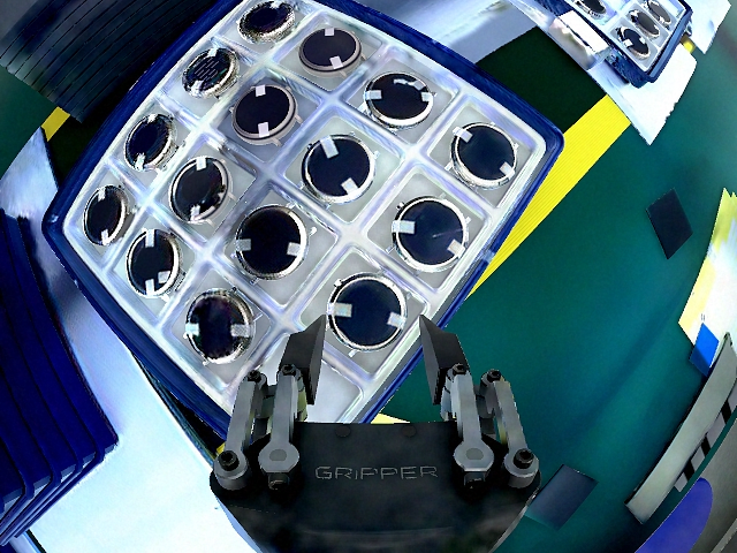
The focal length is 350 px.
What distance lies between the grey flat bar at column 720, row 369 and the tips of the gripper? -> Measured at the fingertips, my distance to the grey flat bar is 15.1 in.
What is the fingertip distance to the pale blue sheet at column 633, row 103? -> Distance from the fingertips to the pale blue sheet at column 633, row 103: 13.8 in.
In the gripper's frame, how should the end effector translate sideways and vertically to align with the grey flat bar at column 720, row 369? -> In the tool frame, pointing the fingers straight at the grey flat bar at column 720, row 369 calls for a shift of 14.7 in right and 3.5 in down.
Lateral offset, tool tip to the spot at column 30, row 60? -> In the left-right direction, the spot at column 30, row 60 is displaced from the claw by 11.4 in left.
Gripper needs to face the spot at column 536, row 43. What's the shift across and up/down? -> Lining the jaws up with the spot at column 536, row 43 requires a translation of 6.5 in right and 8.0 in up.
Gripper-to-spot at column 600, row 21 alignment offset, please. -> The sideways and vertical offset from the gripper's axis to the spot at column 600, row 21 is 10.1 in right and 10.0 in up.
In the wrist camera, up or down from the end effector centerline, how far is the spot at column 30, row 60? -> In the gripper frame, the vertical correction needed to align with the spot at column 30, row 60 is 7.9 in up.
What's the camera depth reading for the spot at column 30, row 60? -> The camera is separated from the spot at column 30, row 60 by 6.3 in.
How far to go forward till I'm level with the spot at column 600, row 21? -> The approach depth from the fingertips to the spot at column 600, row 21 is about 7.2 in.
